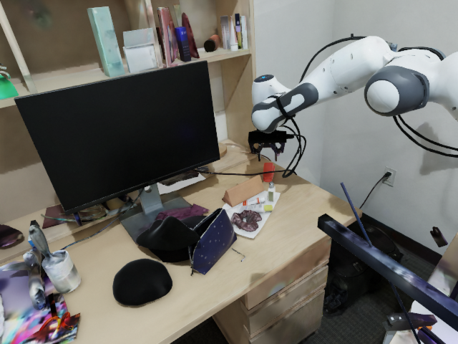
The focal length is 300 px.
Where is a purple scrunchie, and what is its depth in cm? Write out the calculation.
Pixel: (247, 225)
Endpoints: (232, 215), (257, 223)
Apparent size = sqrt((257 - 232)^2 + (223 - 215)^2) = 26 px
Physical size ≈ 9.0 cm
Distance = focal length * physical size / apparent size = 300 * 9.0 / 26 = 103.8 cm
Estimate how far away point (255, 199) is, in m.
1.117
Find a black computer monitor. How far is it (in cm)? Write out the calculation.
Pixel: (134, 113)
Endpoints: (48, 177), (218, 144)
Apparent size = sqrt((218 - 48)^2 + (177 - 144)^2) = 173 px
Physical size ≈ 53.0 cm
Distance = focal length * physical size / apparent size = 300 * 53.0 / 173 = 91.9 cm
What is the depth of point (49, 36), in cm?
98.9
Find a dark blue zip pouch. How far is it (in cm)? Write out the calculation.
Pixel: (212, 236)
Endpoints: (190, 260), (230, 220)
Apparent size = sqrt((230 - 190)^2 + (260 - 220)^2) = 57 px
Physical size ≈ 17.4 cm
Distance = focal length * physical size / apparent size = 300 * 17.4 / 57 = 91.6 cm
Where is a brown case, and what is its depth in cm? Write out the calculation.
Pixel: (257, 185)
Endpoints: (224, 201), (261, 182)
Apparent size = sqrt((261 - 224)^2 + (201 - 182)^2) = 42 px
Physical size ≈ 16.8 cm
Distance = focal length * physical size / apparent size = 300 * 16.8 / 42 = 120.0 cm
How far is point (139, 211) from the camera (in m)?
1.133
